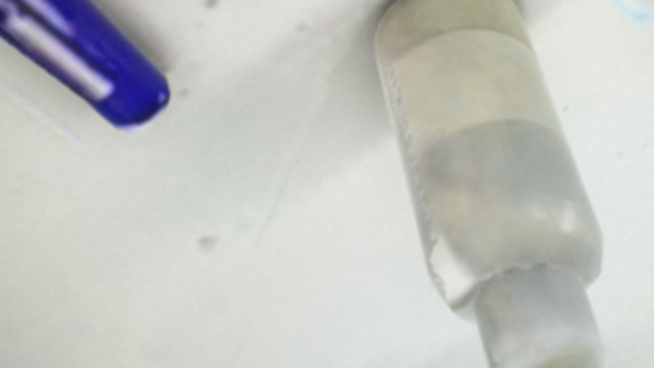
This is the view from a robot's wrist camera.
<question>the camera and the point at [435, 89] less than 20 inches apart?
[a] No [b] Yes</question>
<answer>[b] Yes</answer>
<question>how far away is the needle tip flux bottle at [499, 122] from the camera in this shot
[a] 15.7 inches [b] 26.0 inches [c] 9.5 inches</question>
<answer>[c] 9.5 inches</answer>
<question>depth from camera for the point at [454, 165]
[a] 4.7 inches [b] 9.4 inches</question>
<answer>[b] 9.4 inches</answer>
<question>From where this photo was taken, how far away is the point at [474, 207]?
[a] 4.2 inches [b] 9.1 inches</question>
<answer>[b] 9.1 inches</answer>
